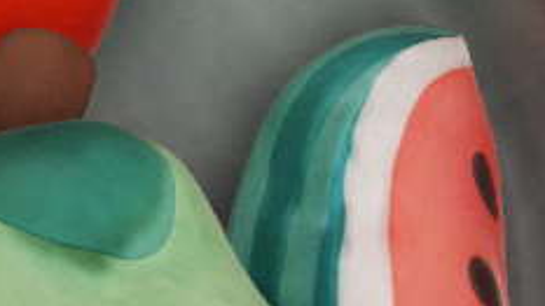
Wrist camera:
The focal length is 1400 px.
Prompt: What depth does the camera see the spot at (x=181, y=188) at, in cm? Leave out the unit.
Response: 17.8

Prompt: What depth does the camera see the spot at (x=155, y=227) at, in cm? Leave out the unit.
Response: 17.0

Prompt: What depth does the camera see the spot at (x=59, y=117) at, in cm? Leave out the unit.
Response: 18.3

